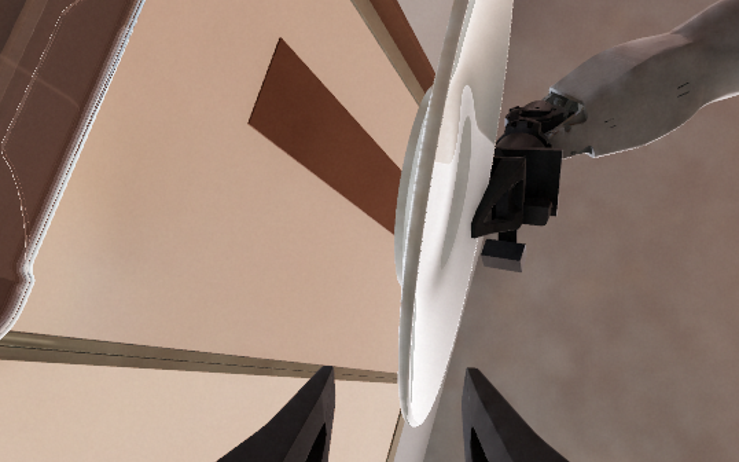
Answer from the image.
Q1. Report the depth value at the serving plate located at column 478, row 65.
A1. 256 mm

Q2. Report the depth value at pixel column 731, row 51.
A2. 421 mm

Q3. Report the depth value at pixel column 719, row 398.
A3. 1200 mm

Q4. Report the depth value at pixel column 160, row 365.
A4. 581 mm

